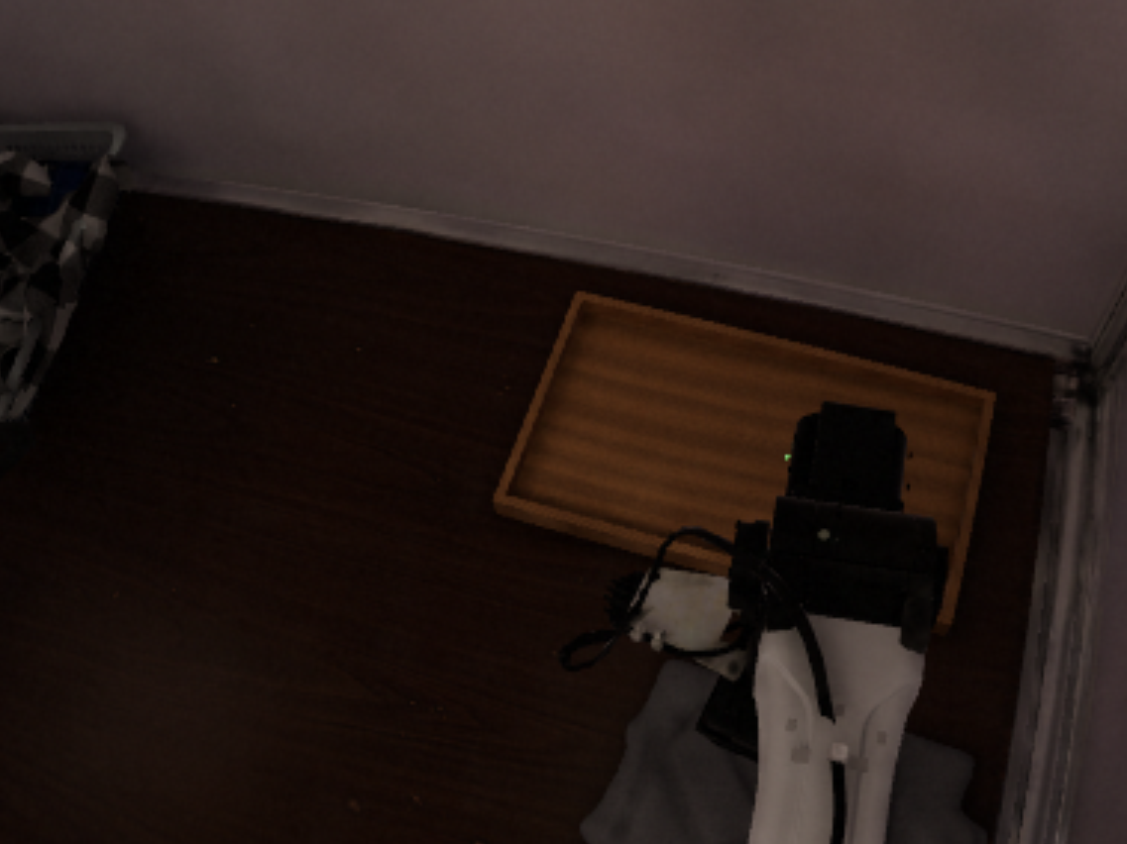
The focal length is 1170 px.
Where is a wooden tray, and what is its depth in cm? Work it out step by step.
Location: (637, 313)
Endpoints: (576, 298), (992, 400)
Size in pixels = √((992 − 576)² + (400 − 298)²) = 428 px
Physical size ≈ 36.5 cm
Depth = focal length × physical size / size in pixels = 1170 × 36.5 / 428 = 99.8 cm
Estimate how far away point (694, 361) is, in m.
0.985
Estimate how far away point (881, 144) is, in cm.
86.2
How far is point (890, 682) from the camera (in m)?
0.409
